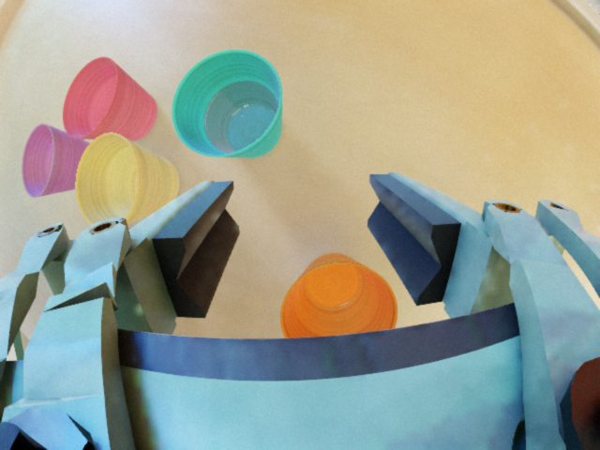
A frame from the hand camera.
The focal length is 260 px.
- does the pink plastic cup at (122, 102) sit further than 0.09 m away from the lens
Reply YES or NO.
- YES.
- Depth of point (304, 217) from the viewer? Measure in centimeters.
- 23.9 cm.
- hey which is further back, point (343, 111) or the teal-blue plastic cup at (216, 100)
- Point (343, 111).
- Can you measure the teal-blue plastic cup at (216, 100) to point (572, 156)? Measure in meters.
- 0.430 m.
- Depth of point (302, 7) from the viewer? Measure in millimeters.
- 216 mm.
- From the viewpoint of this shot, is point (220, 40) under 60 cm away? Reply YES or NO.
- YES.
